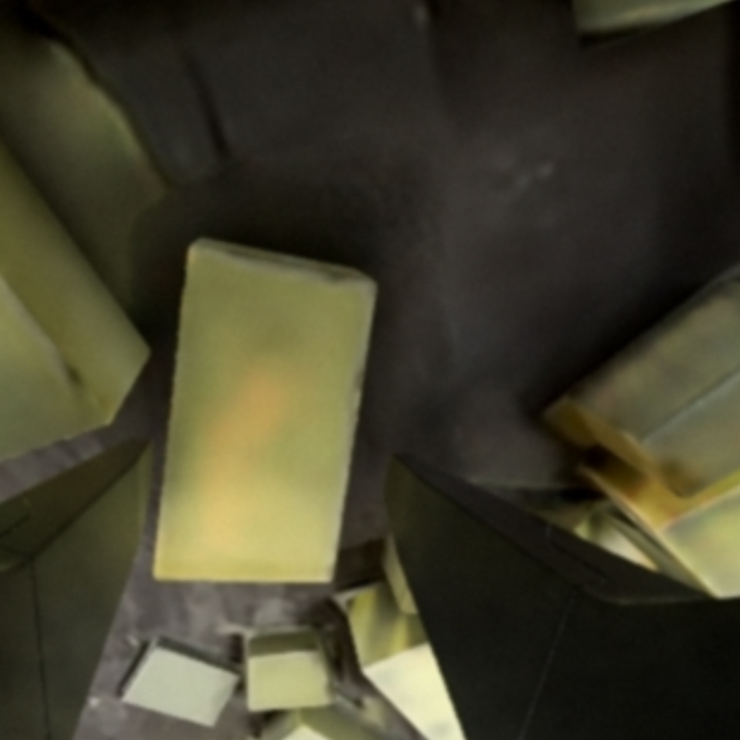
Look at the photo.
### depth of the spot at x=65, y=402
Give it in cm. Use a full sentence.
The estimated depth of the spot at x=65, y=402 from the camera is 6.4 cm.

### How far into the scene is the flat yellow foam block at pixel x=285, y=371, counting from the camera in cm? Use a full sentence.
Along the camera's viewing axis, the flat yellow foam block at pixel x=285, y=371 is 9.3 cm out.

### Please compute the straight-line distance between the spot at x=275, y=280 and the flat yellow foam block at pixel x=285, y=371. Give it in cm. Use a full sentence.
The estimated distance from the flat yellow foam block at pixel x=285, y=371 to the spot at x=275, y=280 is 1.6 cm.

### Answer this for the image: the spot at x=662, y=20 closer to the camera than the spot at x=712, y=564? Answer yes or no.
Yes

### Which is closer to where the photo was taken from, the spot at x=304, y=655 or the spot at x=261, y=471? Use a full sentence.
Out of the spot at x=304, y=655 and the spot at x=261, y=471, closest to the camera is the spot at x=261, y=471.

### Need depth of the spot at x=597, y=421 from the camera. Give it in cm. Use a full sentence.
The spot at x=597, y=421 sits 11.8 cm from the camera.

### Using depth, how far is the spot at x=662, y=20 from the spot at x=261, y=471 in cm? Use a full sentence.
Measured in 3D, the distance from the spot at x=662, y=20 to the spot at x=261, y=471 is 9.1 cm.

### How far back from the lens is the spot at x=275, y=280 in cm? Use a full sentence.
The camera depth at the spot at x=275, y=280 is 8.7 cm.

